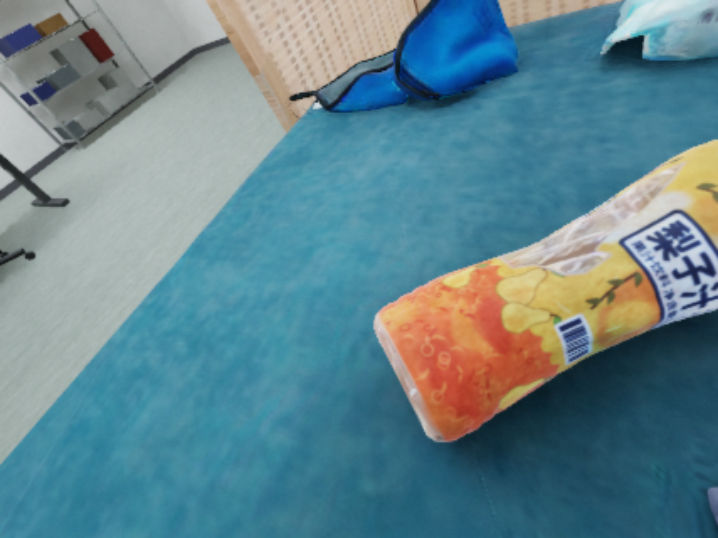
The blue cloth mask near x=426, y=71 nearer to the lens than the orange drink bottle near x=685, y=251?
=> Nope.
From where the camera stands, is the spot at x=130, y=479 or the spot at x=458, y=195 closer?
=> The spot at x=130, y=479.
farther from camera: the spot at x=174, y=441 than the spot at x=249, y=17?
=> Nope.
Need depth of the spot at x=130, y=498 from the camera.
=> 22.7cm.
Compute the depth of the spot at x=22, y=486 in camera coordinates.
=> 26.4cm.
